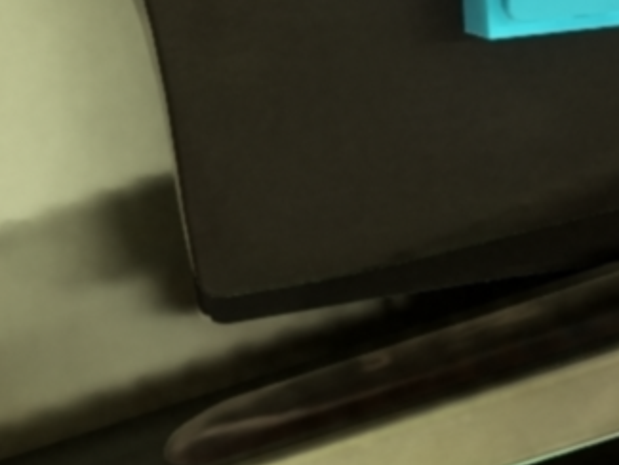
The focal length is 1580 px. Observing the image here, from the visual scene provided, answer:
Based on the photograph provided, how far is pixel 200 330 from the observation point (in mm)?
361

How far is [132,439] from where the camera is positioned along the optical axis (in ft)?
1.154

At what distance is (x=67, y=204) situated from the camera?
0.351m

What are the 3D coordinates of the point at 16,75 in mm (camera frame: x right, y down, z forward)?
(-64, -34, 343)

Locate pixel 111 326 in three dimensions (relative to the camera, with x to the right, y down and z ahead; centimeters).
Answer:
(-4.5, 2.1, 35.9)

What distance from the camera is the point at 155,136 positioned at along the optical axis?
349 millimetres

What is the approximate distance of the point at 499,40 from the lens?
0.313 meters

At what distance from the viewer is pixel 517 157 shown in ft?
1.043

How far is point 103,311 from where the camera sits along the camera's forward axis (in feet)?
1.175

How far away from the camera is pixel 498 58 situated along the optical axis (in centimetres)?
31.4

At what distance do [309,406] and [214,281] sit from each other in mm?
35

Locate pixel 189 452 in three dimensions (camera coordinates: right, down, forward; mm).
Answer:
(-25, 46, 329)

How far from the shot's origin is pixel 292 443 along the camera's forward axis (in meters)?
0.293
